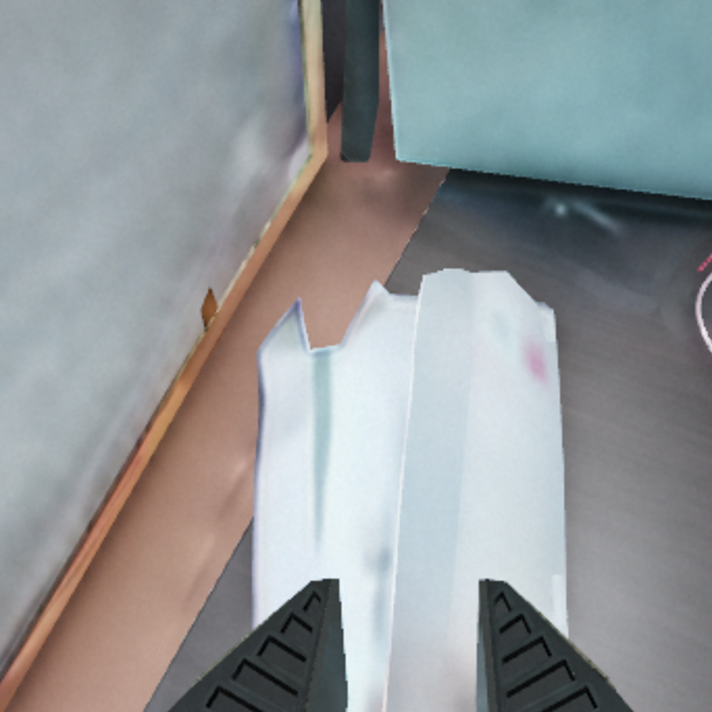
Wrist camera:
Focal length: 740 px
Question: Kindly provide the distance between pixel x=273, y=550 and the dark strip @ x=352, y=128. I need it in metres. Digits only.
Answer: 0.164

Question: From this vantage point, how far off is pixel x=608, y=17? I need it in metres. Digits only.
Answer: 0.198

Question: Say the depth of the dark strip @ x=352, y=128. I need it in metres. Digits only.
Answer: 0.284

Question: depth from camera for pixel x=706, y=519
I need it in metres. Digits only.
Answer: 0.204

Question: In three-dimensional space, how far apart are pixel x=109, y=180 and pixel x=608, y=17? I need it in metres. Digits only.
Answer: 0.141

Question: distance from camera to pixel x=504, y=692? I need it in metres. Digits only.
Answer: 0.096

